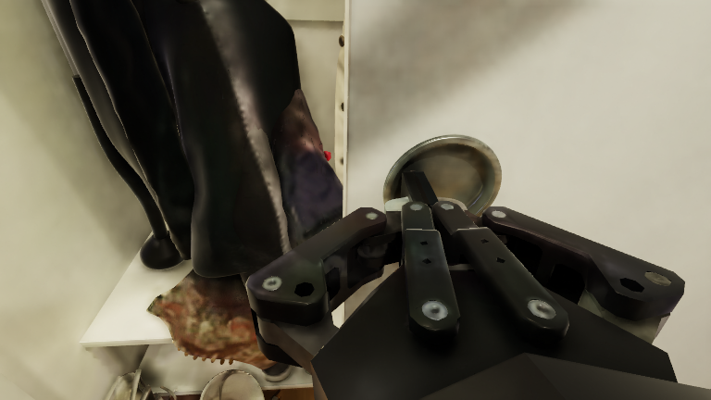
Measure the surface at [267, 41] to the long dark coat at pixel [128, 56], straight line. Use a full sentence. From the surface at [267, 41] to the long dark coat at pixel [128, 56] it is 19.4 centimetres.
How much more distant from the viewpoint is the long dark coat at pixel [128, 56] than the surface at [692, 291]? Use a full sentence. The depth gap between the surface at [692, 291] and the farther long dark coat at pixel [128, 56] is 19.2 centimetres.
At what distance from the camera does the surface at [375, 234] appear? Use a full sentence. The range from the camera to the surface at [375, 234] is 12.0 centimetres.
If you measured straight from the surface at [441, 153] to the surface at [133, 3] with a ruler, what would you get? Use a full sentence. The surface at [441, 153] and the surface at [133, 3] are 54.9 centimetres apart.
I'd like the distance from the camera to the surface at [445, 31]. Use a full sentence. The distance from the camera to the surface at [445, 31] is 12.4 centimetres.
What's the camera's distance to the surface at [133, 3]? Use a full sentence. The distance from the camera to the surface at [133, 3] is 46.9 centimetres.
